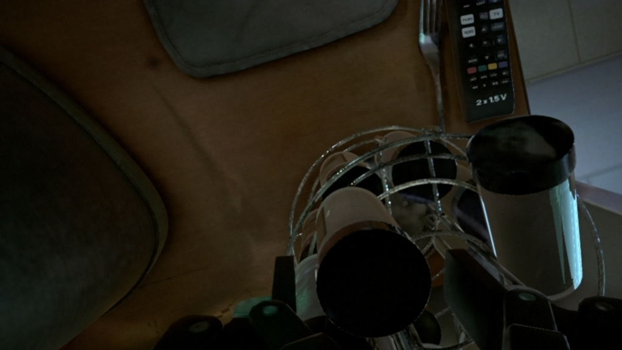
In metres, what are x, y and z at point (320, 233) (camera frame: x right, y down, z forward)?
(0.004, 0.028, 0.200)

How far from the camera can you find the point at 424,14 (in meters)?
0.372

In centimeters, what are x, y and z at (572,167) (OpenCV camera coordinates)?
(11.1, -0.3, 18.0)

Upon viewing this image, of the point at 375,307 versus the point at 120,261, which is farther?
the point at 120,261

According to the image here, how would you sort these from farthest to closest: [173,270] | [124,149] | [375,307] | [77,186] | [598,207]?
1. [598,207]
2. [173,270]
3. [124,149]
4. [77,186]
5. [375,307]

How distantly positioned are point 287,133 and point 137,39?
15.3 cm

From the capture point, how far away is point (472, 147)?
0.656ft

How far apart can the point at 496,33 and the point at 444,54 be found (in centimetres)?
4.5

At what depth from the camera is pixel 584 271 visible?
0.418m

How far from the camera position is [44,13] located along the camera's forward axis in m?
0.358

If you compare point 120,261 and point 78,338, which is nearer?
point 120,261

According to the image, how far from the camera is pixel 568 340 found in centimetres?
11.3

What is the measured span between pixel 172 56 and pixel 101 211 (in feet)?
0.478

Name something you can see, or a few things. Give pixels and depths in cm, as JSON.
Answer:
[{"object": "wire spice rack", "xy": [424, 234], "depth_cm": 22.5}, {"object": "black remote control", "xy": [485, 88], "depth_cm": 36.0}, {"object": "fork", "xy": [431, 42], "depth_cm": 37.4}]

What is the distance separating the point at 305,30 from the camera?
0.360m

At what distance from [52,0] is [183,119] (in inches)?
5.66

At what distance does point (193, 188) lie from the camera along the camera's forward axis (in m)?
0.394

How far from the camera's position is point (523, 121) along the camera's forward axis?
0.657 ft
